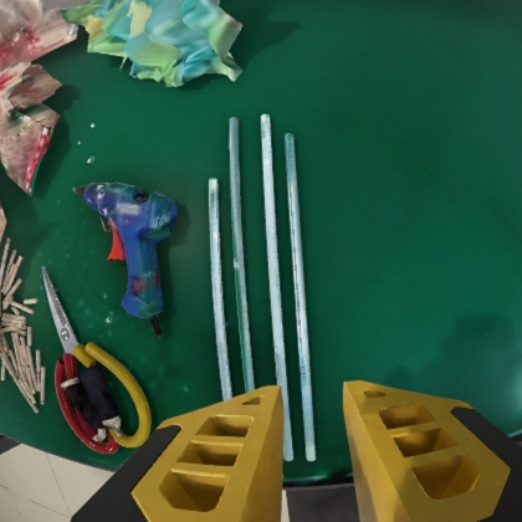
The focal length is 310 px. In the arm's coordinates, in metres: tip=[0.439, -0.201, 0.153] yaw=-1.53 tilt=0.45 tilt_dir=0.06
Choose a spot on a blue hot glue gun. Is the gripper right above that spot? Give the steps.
Blue hot glue gun: pixel (124, 211)
Where the gripper would land: (307, 326)
Error right in the image: about -0.141 m
Error up in the image: about 0.098 m
Image right, in the arm's axes = (cos(yaw), sin(yaw)) = (cos(-1.53), sin(-1.53)) = (0.041, -0.999)
Image up, in the arm's axes = (-sin(yaw), cos(yaw)) = (0.999, 0.041)
Move = error right * image right + error up * image up = -0.141 * (0.041, -0.999) + 0.098 * (0.999, 0.041) = (0.092, 0.145) m
New position = tip + move = (0.439, -0.201) + (0.092, 0.145) = (0.531, -0.056) m
Distance to move = sqrt(0.092^2 + 0.145^2) = 0.172 m
Lined up (within 0.02 m)? 0.172 >= 0.02, so no
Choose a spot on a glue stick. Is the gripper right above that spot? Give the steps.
Glue stick: pixel (281, 378)
Where the gripper would land: (307, 326)
Error right in the image: about -0.023 m
Error up in the image: about -0.040 m
Image right, in the arm's axes = (cos(yaw), sin(yaw)) = (cos(-1.53), sin(-1.53)) = (0.041, -0.999)
Image up, in the arm's axes = (-sin(yaw), cos(yaw)) = (0.999, 0.041)
Move = error right * image right + error up * image up = -0.023 * (0.041, -0.999) + (-0.040) * (0.999, 0.041) = (-0.041, 0.021) m
New position = tip + move = (0.439, -0.201) + (-0.041, 0.021) = (0.398, -0.180) m
Distance to move = sqrt((-0.041)^2 + 0.021^2) = 0.046 m
Lined up (within 0.02 m)? 0.046 >= 0.02, so no
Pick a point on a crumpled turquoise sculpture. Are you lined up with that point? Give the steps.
Crumpled turquoise sculpture: pixel (173, 26)
Where the gripper would land: (307, 326)
Error right in the image: about -0.104 m
Error up in the image: about 0.270 m
Image right, in the arm's axes = (cos(yaw), sin(yaw)) = (cos(-1.53), sin(-1.53)) = (0.041, -0.999)
Image up, in the arm's axes = (-sin(yaw), cos(yaw)) = (0.999, 0.041)
Move = error right * image right + error up * image up = -0.104 * (0.041, -0.999) + 0.270 * (0.999, 0.041) = (0.265, 0.115) m
New position = tip + move = (0.439, -0.201) + (0.265, 0.115) = (0.704, -0.086) m
Distance to move = sqrt(0.265^2 + 0.115^2) = 0.289 m
Lined up (within 0.02 m)? 0.289 >= 0.02, so no
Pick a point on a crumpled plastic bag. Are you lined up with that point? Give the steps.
Crumpled plastic bag: pixel (5, 121)
Where the gripper would land: (307, 326)
Error right in the image: about -0.313 m
Error up in the image: about 0.220 m
Image right, in the arm's axes = (cos(yaw), sin(yaw)) = (cos(-1.53), sin(-1.53)) = (0.041, -0.999)
Image up, in the arm's axes = (-sin(yaw), cos(yaw)) = (0.999, 0.041)
Move = error right * image right + error up * image up = -0.313 * (0.041, -0.999) + 0.220 * (0.999, 0.041) = (0.207, 0.322) m
New position = tip + move = (0.439, -0.201) + (0.207, 0.322) = (0.646, 0.121) m
Distance to move = sqrt(0.207^2 + 0.322^2) = 0.383 m
Lined up (within 0.02 m)? 0.383 >= 0.02, so no
